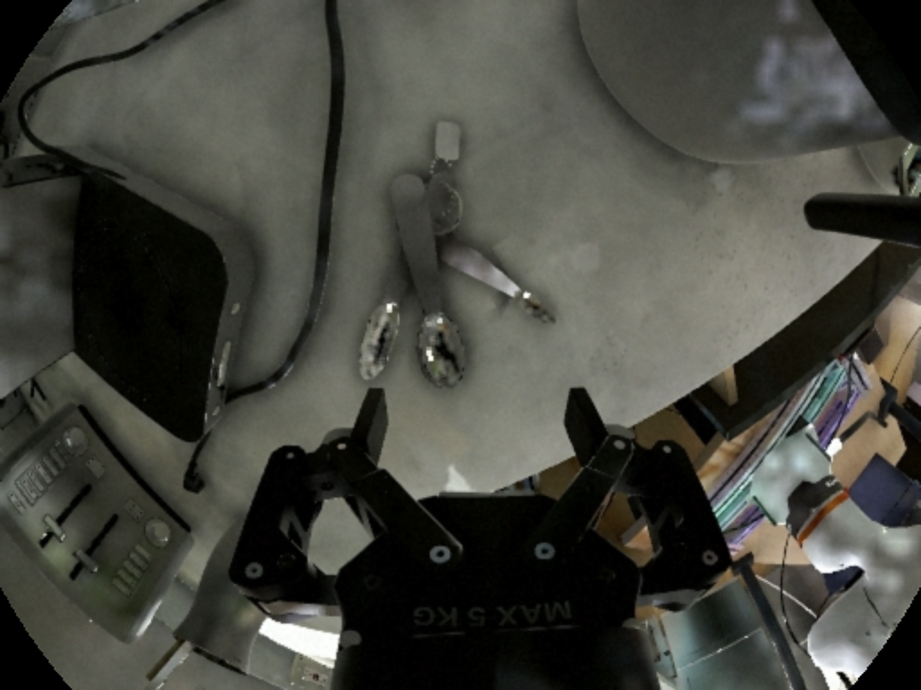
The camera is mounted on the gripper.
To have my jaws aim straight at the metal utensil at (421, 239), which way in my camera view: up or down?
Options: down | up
up
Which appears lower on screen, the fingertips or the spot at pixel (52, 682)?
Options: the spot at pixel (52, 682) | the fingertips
the spot at pixel (52, 682)
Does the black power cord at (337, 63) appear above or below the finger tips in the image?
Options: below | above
above
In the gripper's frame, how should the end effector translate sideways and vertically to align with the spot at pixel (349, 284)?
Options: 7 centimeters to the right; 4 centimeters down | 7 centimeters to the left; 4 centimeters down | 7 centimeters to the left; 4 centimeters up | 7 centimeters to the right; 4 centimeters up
7 centimeters to the left; 4 centimeters up
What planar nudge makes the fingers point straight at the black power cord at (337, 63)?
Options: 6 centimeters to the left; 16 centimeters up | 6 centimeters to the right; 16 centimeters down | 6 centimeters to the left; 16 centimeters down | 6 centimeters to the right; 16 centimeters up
6 centimeters to the left; 16 centimeters up
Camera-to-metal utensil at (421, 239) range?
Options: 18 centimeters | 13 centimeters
18 centimeters
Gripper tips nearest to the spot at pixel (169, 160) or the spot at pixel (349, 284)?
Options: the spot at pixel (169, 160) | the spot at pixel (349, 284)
the spot at pixel (349, 284)
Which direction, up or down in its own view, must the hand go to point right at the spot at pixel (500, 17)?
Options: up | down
up
